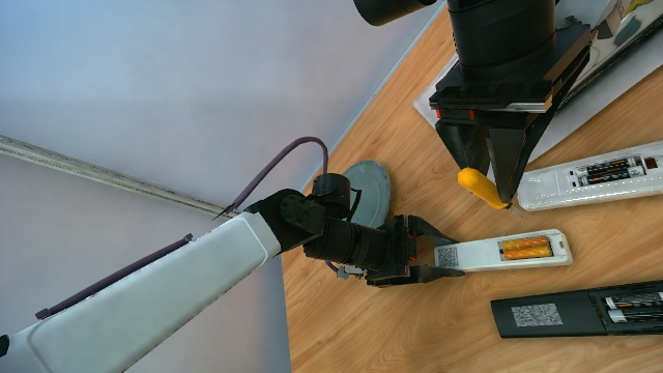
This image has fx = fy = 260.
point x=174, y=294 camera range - 196 mm
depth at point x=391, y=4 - 192 mm
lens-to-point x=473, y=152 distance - 220 mm
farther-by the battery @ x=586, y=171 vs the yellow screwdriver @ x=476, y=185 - 67 mm
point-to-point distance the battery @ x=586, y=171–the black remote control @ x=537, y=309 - 154 mm
